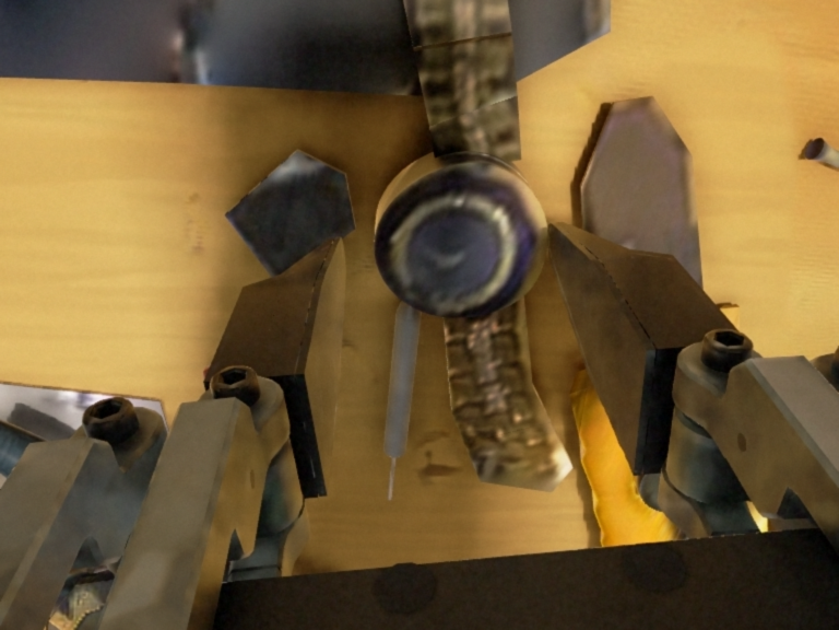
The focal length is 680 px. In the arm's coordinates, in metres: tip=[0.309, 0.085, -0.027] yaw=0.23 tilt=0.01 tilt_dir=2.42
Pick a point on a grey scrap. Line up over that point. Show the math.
Grey scrap: pixel (286, 218)
Where the gripper would land: (442, 225)
Gap right in the image ≈ -0.033 m
Gap up in the image ≈ 0.005 m
Image right, in the arm's axes = (cos(yaw), sin(yaw)) = (cos(0.23), sin(0.23)) = (0.974, 0.228)
Image up, in the arm's axes = (-sin(yaw), cos(yaw)) = (-0.228, 0.974)
Move = gap right × image right + gap up × image up = -0.033 × (0.974, 0.228) + 0.005 × (-0.228, 0.974) = (-0.033, -0.003) m
Target = tip + move = (0.309, 0.085) + (-0.033, -0.003) = (0.276, 0.082) m
Distance to move = √((-0.033)² + (-0.003)²) = 0.033 m
Already lined up (within 0.02 m)? 0.033 ≥ 0.02, so no
